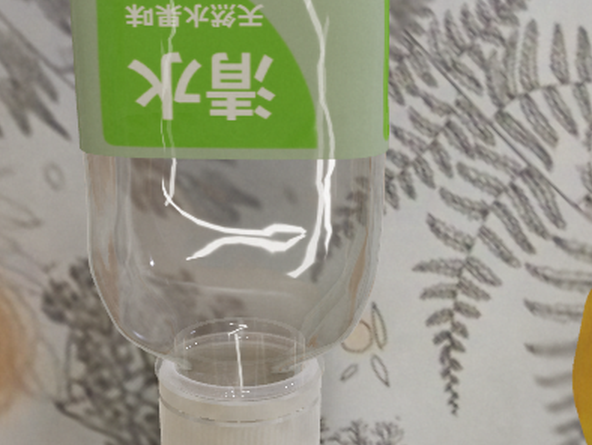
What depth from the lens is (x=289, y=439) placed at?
171 millimetres

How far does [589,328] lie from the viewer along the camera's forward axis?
10.4cm

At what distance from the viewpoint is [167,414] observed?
0.17 meters

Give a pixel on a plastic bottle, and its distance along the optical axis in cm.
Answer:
(283, 81), 14.1 cm

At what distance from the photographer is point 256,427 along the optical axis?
167 millimetres

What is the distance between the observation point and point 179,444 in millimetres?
172

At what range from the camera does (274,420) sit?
0.552ft

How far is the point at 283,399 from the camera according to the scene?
168mm

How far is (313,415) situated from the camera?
6.91 inches
